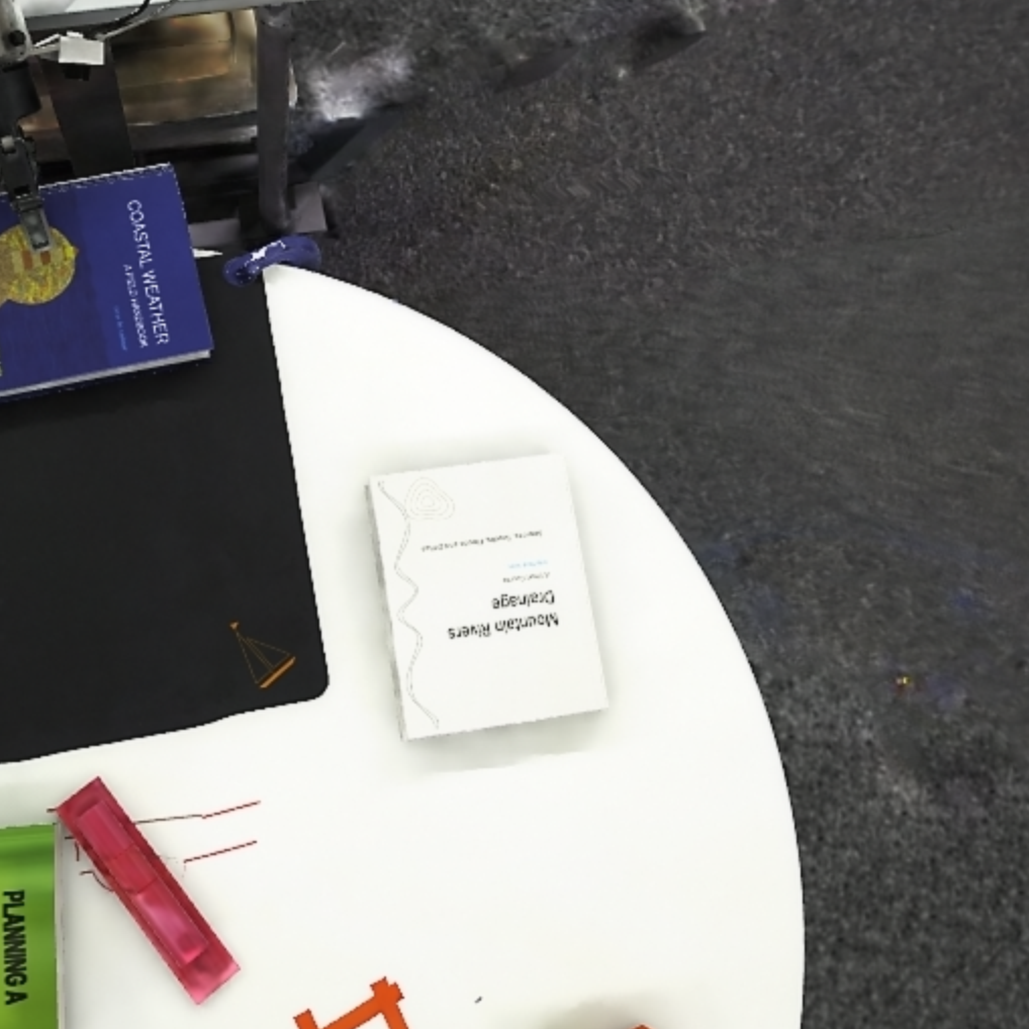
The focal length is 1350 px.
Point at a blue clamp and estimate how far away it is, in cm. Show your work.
Location: (310, 259)
Edges: (222, 269), (319, 251)
Apparent span = sqrt((319 - 222)**2 + (269 - 251)**2) = 99 px
Real span ~ 9.4 cm
Depth = focal length * real span / apparent span = 1350 * 9.4 / 99 = 128.2 cm
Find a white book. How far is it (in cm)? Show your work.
Location: (508, 653)
Edges: (464, 465), (505, 725)
Apparent span = sqrt((505 - 464)**2 + (725 - 465)**2) = 263 px
Real span ~ 23.5 cm
Depth = focal length * real span / apparent span = 1350 * 23.5 / 263 = 120.6 cm
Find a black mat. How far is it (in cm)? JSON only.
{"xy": [128, 506], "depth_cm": 122.4}
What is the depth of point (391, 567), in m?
1.206
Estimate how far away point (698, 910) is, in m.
1.205
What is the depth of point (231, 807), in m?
1.172
